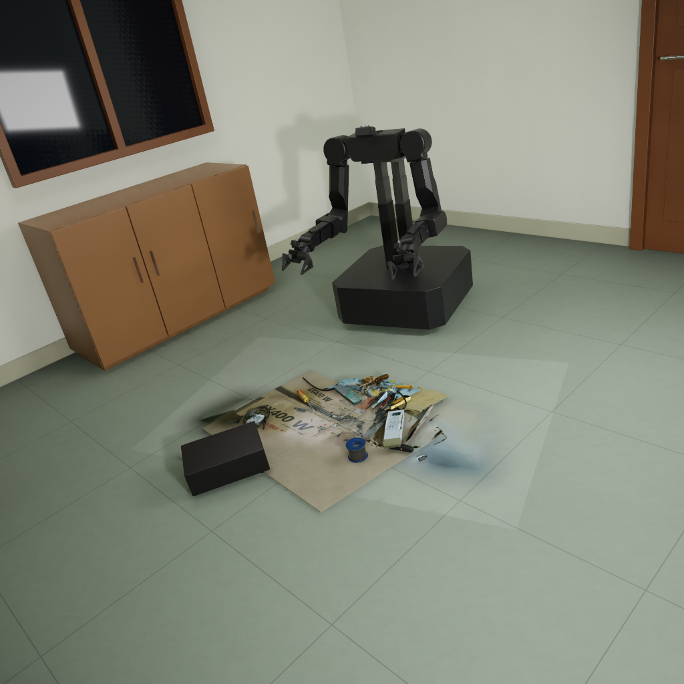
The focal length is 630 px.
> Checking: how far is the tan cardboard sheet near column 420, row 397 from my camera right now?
2.62 m.
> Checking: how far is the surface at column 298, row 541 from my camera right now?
2.04 m.
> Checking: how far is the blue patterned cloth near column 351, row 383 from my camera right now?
2.77 m.
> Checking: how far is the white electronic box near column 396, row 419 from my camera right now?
2.45 m.
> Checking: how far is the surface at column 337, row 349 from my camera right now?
3.17 m.
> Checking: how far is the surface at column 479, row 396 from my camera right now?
2.59 m.
